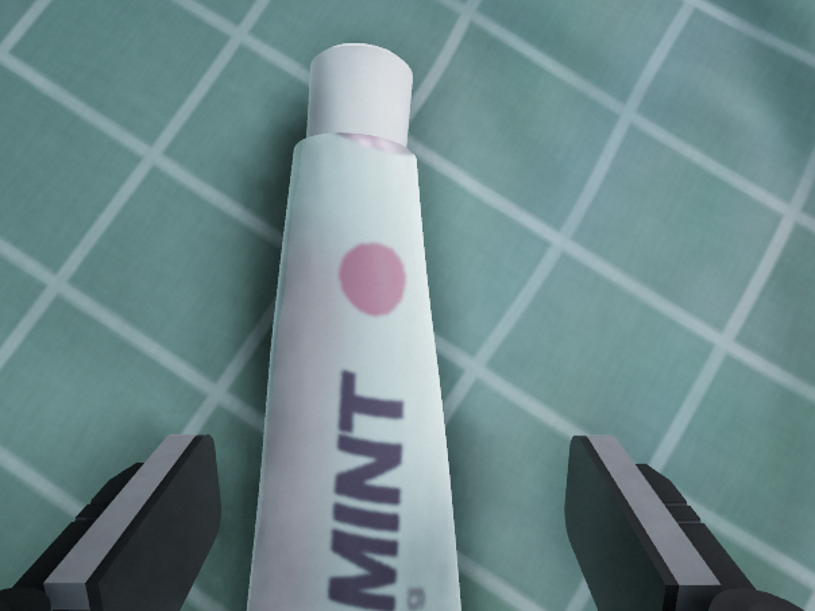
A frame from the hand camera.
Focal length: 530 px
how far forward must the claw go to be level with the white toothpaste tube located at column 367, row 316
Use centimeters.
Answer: About 1.1 cm, forward only.
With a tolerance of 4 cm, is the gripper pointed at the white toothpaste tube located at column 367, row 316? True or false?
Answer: True.
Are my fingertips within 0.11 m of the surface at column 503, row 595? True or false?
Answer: True.
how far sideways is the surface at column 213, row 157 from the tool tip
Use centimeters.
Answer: 4.6 cm to the left.
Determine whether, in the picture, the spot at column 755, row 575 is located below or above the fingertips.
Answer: In the picture, the spot at column 755, row 575 is below the fingertips.
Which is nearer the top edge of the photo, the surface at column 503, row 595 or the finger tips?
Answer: The finger tips are closer to the top edge than the surface at column 503, row 595.
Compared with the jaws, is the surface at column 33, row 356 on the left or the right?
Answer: Hmm, left.
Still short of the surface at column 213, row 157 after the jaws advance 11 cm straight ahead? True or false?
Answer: False.
